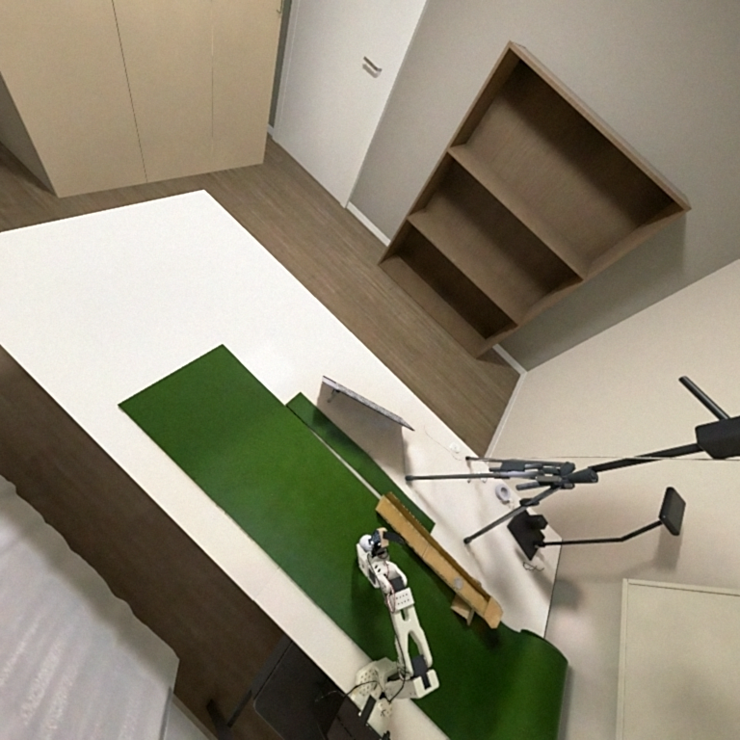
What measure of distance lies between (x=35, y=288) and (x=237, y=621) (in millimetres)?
1363

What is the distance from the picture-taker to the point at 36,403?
125.8 centimetres

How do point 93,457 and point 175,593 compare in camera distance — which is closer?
point 175,593

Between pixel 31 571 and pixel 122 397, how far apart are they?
54.1cm

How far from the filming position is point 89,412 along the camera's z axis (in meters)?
0.733

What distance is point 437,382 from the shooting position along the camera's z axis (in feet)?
7.531

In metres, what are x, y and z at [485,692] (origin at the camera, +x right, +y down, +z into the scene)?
(0.313, 0.876, 0.808)

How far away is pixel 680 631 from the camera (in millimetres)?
733

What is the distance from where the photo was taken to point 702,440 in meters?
0.487

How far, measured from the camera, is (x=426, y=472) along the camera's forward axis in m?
1.051

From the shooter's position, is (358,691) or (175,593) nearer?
(358,691)

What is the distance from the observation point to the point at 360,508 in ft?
2.936

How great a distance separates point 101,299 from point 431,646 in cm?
134.6

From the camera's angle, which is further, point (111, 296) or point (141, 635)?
point (141, 635)

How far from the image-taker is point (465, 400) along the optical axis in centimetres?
233.2

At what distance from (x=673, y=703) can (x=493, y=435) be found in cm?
167.1

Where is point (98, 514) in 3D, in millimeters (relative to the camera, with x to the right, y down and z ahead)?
(-1082, 575, 1185)
